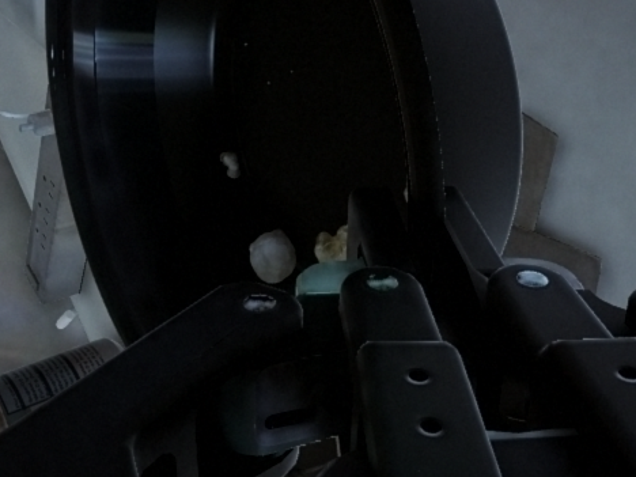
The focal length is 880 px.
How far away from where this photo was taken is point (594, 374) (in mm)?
101

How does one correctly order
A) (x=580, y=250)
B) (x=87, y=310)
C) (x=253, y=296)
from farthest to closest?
(x=87, y=310)
(x=580, y=250)
(x=253, y=296)

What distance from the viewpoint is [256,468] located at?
12.5cm

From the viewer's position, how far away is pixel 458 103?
17.6 cm

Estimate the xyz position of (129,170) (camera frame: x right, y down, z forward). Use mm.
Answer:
(-64, -23, 294)

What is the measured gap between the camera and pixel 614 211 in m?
0.308

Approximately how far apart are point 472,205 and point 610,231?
14.5cm

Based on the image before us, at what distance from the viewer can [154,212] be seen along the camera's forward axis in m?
0.295

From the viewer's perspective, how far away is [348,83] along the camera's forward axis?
243 millimetres

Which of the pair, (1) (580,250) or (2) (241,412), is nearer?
(2) (241,412)

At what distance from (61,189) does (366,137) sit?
41.4cm

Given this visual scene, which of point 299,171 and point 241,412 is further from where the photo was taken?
point 299,171

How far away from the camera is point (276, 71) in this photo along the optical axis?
27.0cm

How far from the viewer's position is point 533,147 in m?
0.325

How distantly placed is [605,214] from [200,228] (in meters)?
0.140

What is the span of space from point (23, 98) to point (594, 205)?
531 millimetres

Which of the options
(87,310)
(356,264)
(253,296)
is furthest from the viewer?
(87,310)

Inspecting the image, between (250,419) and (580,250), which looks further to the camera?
(580,250)

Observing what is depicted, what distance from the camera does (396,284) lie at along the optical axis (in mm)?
127

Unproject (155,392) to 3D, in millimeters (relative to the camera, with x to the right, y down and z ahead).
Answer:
(-19, 18, 101)

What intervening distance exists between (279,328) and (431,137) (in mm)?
50

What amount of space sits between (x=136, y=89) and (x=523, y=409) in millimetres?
196

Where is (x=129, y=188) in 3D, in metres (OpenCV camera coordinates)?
(-0.064, -0.017, 0.294)
